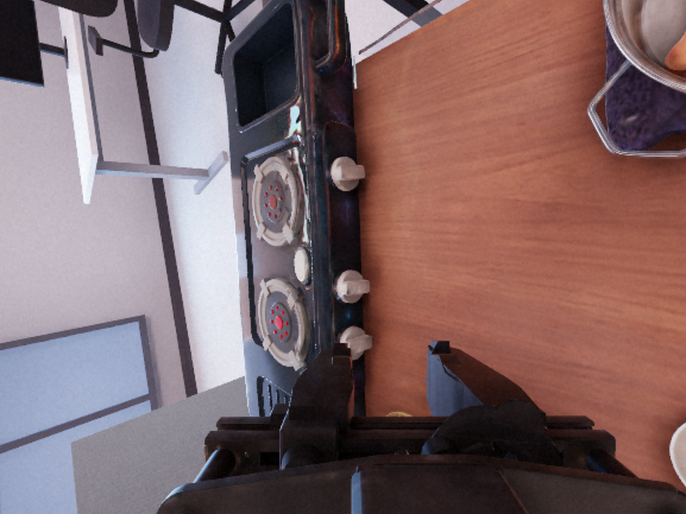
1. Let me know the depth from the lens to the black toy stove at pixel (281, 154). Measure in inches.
11.0 in, roughly.
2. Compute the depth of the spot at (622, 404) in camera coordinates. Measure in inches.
Looks like 6.1 in.
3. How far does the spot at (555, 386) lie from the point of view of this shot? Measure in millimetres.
It's roughly 175 mm from the lens.
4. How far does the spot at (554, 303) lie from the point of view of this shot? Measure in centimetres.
Somewhere near 17.1 cm.
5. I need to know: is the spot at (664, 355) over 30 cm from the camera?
Nope.
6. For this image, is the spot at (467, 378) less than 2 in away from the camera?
Nope.
